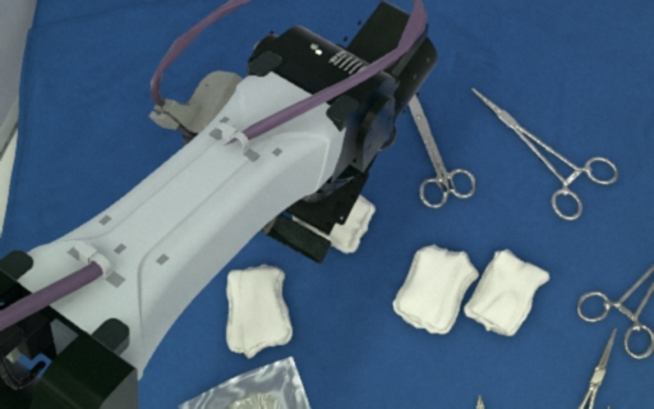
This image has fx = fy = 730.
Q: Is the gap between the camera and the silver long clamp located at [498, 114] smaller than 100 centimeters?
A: yes
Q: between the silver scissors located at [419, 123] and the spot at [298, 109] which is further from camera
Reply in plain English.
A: The silver scissors located at [419, 123] is more distant.
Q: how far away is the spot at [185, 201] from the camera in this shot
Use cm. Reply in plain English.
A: 33.7 centimeters from the camera.
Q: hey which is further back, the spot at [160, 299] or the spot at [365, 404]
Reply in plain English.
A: The spot at [365, 404], it's more distant.
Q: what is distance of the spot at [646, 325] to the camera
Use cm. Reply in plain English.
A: That's 65.1 centimeters.
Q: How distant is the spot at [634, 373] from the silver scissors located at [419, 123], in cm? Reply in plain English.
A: 29.8 centimeters or so.
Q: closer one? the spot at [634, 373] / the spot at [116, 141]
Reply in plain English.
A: The spot at [634, 373], it seems.
